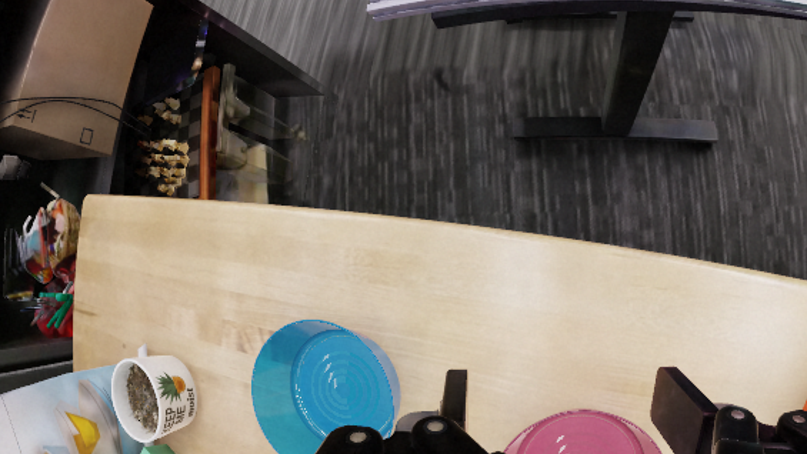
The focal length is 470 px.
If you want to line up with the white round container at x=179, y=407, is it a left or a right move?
Pretty sure it's left.
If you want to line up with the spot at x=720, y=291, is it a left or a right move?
Pretty sure it's right.
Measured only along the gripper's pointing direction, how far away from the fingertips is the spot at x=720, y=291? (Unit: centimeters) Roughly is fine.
It's 14 centimeters.
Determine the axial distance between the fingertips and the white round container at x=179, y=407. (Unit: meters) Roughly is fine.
About 0.17 meters along the axis.
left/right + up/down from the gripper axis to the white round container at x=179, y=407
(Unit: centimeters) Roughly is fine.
Go 30 centimeters to the left and 12 centimeters down.
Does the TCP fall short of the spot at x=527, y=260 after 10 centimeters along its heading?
yes
